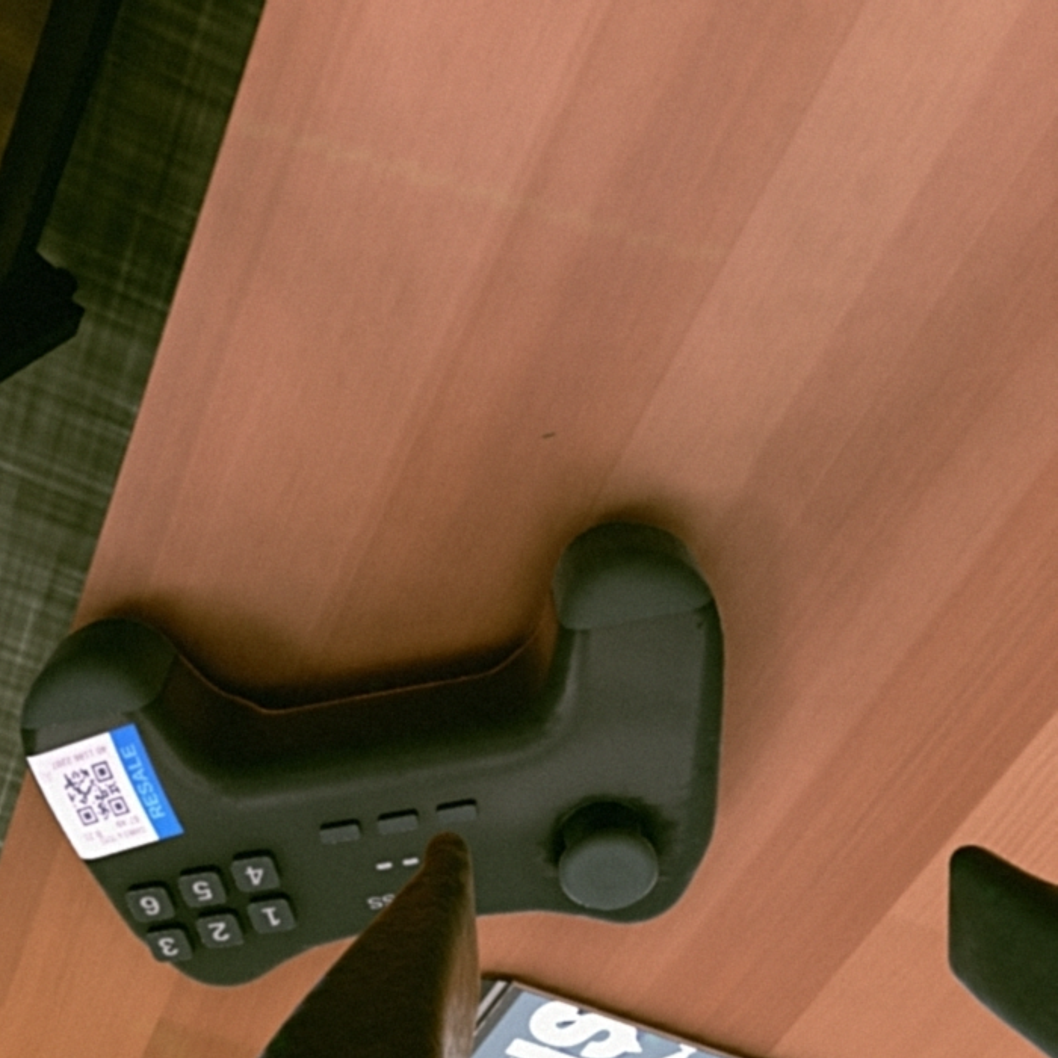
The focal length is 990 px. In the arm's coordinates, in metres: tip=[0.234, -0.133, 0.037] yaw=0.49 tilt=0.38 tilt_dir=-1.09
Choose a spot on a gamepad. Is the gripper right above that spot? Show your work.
Gamepad: pixel (556, 765)
Going straight down, the gripper lands at: (643, 666)
Offset right in the picture ≈ -0.017 m
Offset up in the picture ≈ -0.021 m
Picture right, in the arm's axes = (cos(yaw), sin(yaw)) = (cos(0.49), sin(0.49)) = (0.882, 0.471)
Picture up, in the arm's axes = (-sin(yaw), cos(yaw)) = (-0.471, 0.882)
Move = offset right · picture right + offset up · picture up = -0.017 · (0.882, 0.471) + (-0.021) · (-0.471, 0.882) = (-0.005, -0.027) m
Goal = tip + move = (0.234, -0.133) + (-0.005, -0.027) = (0.229, -0.160) m
Length of the move = √((-0.005)² + (-0.027)²) = 0.027 m
Lined up (within 0.02 m)? 0.027 ≥ 0.02, so no
